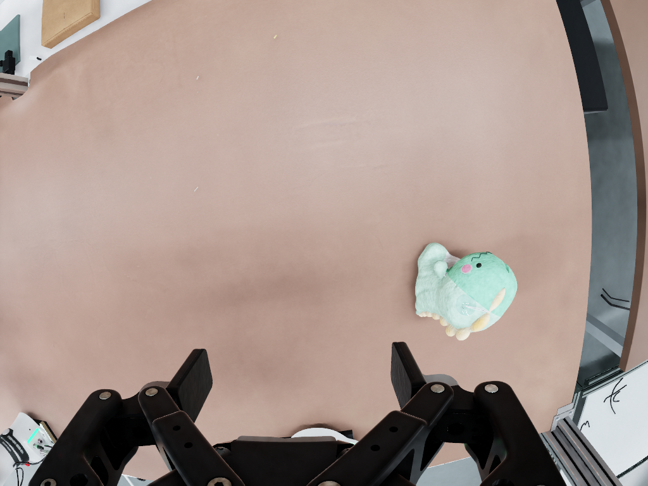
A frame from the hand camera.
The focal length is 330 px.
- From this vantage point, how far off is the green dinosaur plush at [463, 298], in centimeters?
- It's about 42.4cm away.
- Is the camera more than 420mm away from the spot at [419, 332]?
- yes
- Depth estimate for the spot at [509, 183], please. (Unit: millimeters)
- Depth: 552mm.
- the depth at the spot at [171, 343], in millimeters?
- Approximately 644mm.
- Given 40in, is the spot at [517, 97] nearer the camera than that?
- yes
